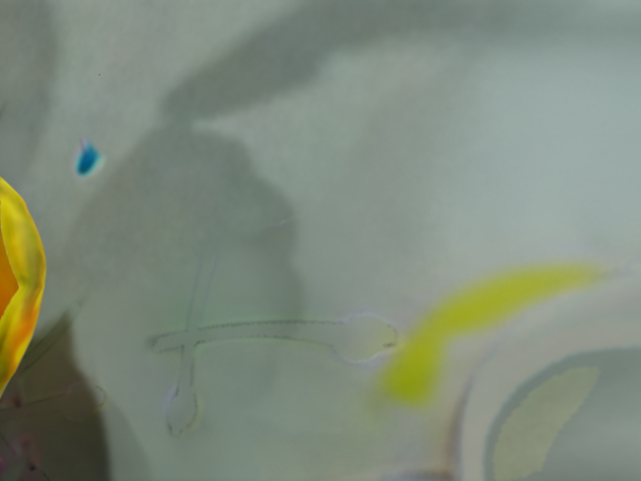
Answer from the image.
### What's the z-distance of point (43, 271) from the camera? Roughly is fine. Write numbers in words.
Six inches.

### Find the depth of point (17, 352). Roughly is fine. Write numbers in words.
Six inches.

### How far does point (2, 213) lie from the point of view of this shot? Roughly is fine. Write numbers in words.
Six inches.

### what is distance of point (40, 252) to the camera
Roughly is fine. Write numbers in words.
Six inches.

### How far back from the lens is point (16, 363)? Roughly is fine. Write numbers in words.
Six inches.

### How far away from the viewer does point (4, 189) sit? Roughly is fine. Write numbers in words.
Six inches.

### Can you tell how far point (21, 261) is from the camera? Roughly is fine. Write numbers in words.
Six inches.

